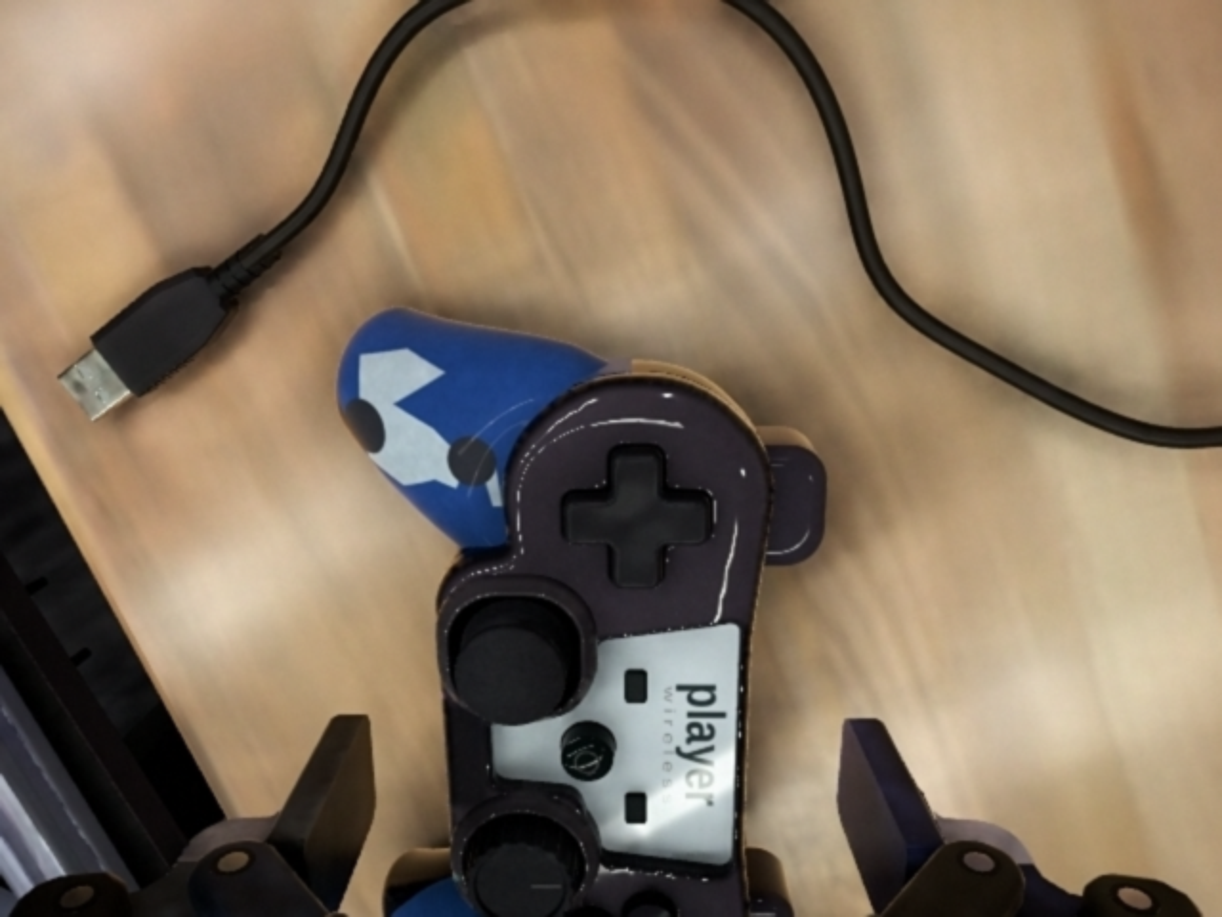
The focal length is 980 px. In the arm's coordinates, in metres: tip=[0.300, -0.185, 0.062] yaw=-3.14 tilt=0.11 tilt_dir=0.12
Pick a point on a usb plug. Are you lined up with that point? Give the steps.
Usb plug: pixel (128, 367)
Going straight down, the gripper lands at: (617, 677)
Error right in the image ≈ -0.105 m
Error up in the image ≈ 0.063 m
Image right, in the arm's axes = (cos(yaw), sin(yaw)) = (cos(-3.14), sin(-3.14)) = (-1.000, -0.002)
Image up, in the arm's axes = (-sin(yaw), cos(yaw)) = (0.002, -1.000)
Move = error right · image right + error up · image up = -0.105 · (-1.000, -0.002) + 0.063 · (0.002, -1.000) = (0.105, -0.063) m
New position = tip + move = (0.300, -0.185) + (0.105, -0.063) = (0.405, -0.248) m
Distance to move = √(0.105² + (-0.063)²) = 0.122 m
Lined up (within 0.02 m)? 0.122 ≥ 0.02, so no
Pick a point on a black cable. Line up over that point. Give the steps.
Black cable: pixel (1209, 436)
Going straight down, the gripper lands at: (617, 677)
Error right in the image ≈ 0.110 m
Error up in the image ≈ 0.057 m
Image right, in the arm's axes = (cos(yaw), sin(yaw)) = (cos(-3.14), sin(-3.14)) = (-1.000, -0.002)
Image up, in the arm's axes = (-sin(yaw), cos(yaw)) = (0.002, -1.000)
Move = error right · image right + error up · image up = 0.110 · (-1.000, -0.002) + 0.057 · (0.002, -1.000) = (-0.110, -0.057) m
New position = tip + move = (0.300, -0.185) + (-0.110, -0.057) = (0.190, -0.242) m
Distance to move = √((-0.110)² + (-0.057)²) = 0.124 m
Lined up already (within 0.02 m)? 0.124 ≥ 0.02, so no
